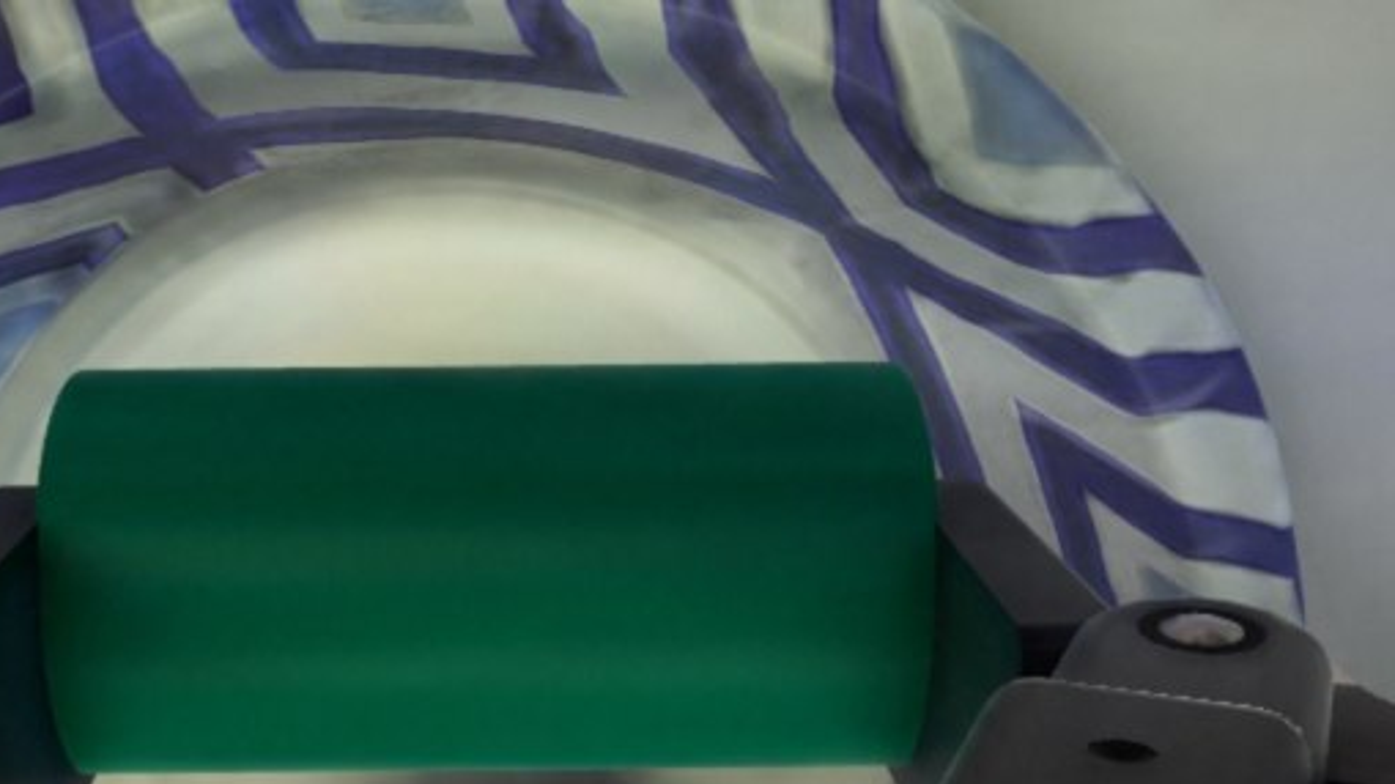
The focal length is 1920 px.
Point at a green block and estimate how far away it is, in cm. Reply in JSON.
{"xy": [771, 566], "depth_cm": 12.6}
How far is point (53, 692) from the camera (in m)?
0.128
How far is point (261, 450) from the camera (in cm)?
12.8
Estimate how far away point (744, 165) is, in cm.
16.5
